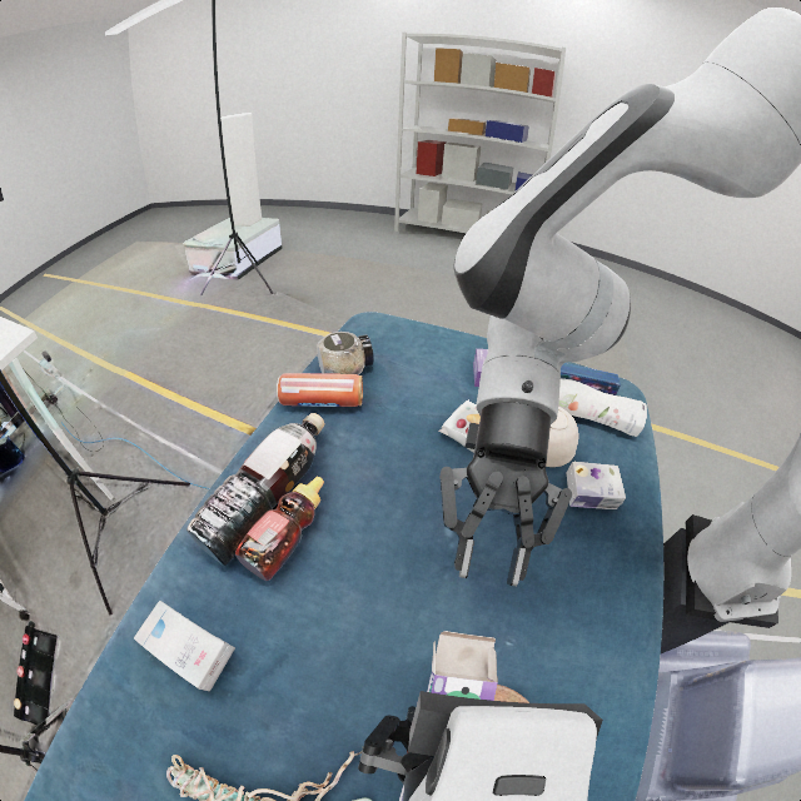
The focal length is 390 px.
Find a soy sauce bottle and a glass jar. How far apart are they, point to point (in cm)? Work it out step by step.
Soy sauce bottle: pixel (255, 476), depth: about 49.0 cm
Glass jar: pixel (344, 352), depth: about 68.3 cm
Difference in the image plane: about 20.9 cm
Depth difference = 68.3 - 49.0 = 19.3 cm
Total distance = sqrt(difference in the image plane^2 + depth difference^2) = sqrt(20.9^2 + 19.3^2) = 28.4 cm
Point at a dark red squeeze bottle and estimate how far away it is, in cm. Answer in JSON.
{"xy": [269, 545], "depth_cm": 43.2}
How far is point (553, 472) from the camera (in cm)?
59.2
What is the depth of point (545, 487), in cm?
35.8
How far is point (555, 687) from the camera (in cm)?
35.4
